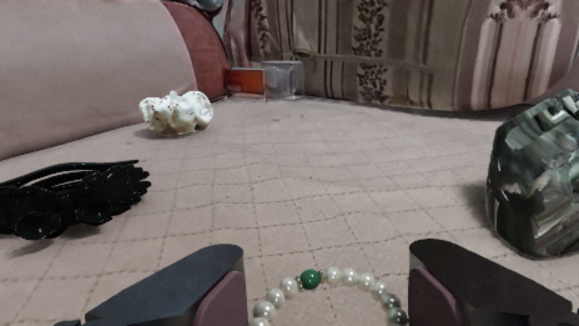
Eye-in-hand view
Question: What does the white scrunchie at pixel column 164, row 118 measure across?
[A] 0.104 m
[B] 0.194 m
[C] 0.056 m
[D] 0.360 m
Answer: C

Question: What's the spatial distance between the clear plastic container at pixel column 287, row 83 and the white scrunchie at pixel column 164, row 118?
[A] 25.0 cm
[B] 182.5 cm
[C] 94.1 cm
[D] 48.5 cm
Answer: A

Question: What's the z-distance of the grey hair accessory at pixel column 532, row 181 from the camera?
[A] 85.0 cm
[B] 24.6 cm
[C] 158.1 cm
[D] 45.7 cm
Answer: B

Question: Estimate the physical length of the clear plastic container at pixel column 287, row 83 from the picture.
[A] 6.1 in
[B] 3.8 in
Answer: A

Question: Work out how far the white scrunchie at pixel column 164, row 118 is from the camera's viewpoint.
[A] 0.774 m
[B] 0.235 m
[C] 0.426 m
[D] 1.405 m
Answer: C

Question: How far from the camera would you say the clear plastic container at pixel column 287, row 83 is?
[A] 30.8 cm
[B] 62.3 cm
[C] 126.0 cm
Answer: B

